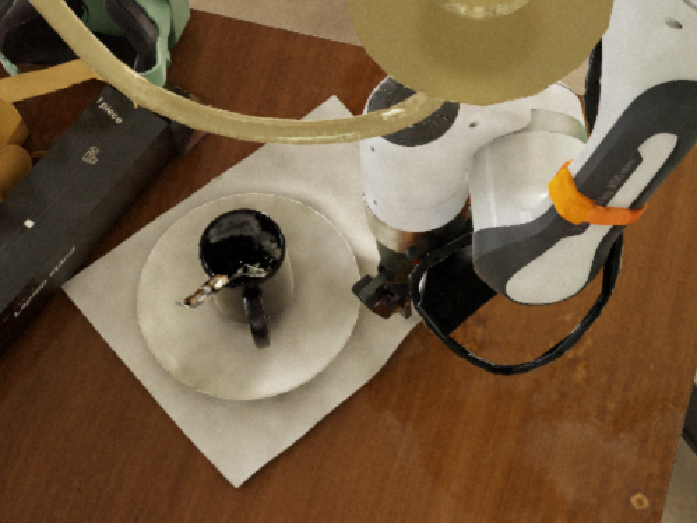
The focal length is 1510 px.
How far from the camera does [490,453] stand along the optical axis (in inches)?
56.00

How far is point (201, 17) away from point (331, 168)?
243mm

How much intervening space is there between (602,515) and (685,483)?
863 millimetres

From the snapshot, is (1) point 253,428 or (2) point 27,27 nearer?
(1) point 253,428

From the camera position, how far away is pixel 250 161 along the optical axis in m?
1.571

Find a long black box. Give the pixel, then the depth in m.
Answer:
[4, 294], 1.449 m

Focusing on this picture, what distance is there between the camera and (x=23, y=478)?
143.9 centimetres

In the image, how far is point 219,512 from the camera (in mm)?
1413

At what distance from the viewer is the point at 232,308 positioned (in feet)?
4.712

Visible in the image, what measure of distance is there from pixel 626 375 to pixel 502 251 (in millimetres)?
383

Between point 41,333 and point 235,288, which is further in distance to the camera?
point 41,333

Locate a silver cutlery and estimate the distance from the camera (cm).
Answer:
(229, 271), 137.2 cm

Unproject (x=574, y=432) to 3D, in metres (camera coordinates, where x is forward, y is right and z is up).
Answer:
(1.426, 0.214, -0.162)

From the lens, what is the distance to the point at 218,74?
1621mm

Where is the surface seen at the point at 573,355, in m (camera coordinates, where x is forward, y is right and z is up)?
(1.460, 0.217, -0.091)

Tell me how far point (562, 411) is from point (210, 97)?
505mm

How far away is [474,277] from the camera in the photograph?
4.111 ft

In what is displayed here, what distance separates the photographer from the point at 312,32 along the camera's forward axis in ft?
8.465

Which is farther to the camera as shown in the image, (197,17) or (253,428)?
(197,17)
